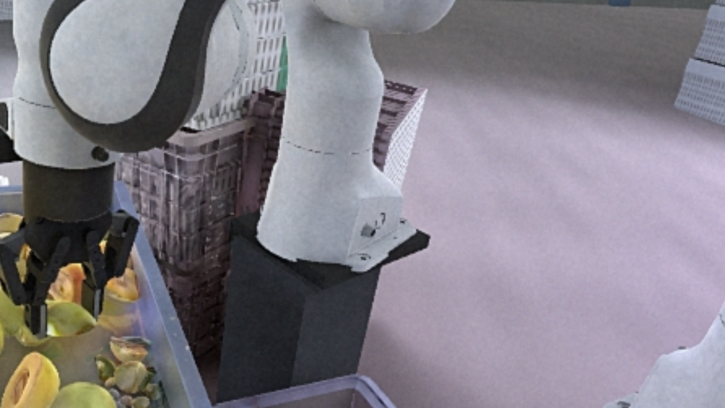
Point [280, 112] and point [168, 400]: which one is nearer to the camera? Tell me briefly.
Going with point [168, 400].

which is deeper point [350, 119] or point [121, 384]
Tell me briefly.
Point [350, 119], by depth.

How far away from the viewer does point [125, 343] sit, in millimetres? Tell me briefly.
Depth: 562 mm.

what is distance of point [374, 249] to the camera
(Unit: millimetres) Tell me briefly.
Roughly 826 mm from the viewpoint.

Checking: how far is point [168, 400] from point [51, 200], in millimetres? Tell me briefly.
Approximately 210 mm.

